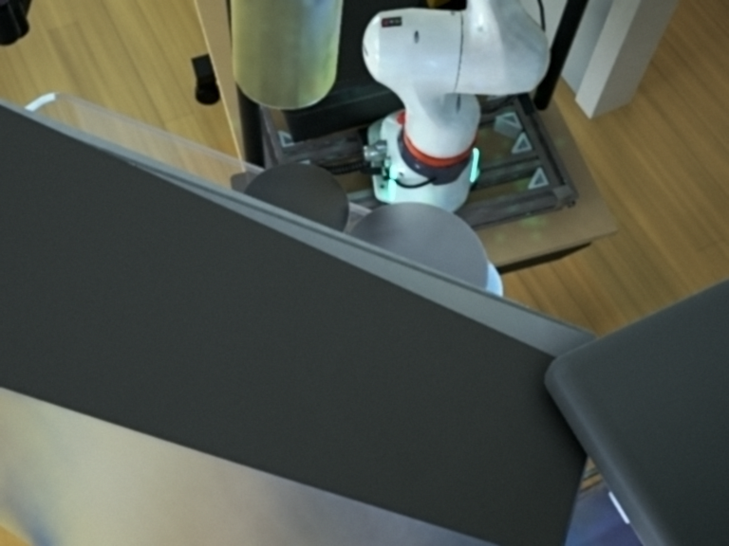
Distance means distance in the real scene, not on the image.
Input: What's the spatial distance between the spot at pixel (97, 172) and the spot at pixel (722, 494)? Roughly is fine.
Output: Looks like 0.26 m.
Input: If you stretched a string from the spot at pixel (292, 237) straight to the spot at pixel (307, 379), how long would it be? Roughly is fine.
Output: Best guess: 0.06 m.
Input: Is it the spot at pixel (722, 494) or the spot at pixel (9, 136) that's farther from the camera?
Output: It would be the spot at pixel (9, 136).
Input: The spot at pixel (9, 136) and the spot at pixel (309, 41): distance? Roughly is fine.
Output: I get 0.21 m.
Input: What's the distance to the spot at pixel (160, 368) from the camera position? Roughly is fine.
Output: Close to 0.32 m.
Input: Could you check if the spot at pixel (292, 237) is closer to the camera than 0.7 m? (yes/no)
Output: Yes.
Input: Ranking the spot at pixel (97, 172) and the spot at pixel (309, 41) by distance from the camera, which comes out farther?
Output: The spot at pixel (309, 41) lies farther out.
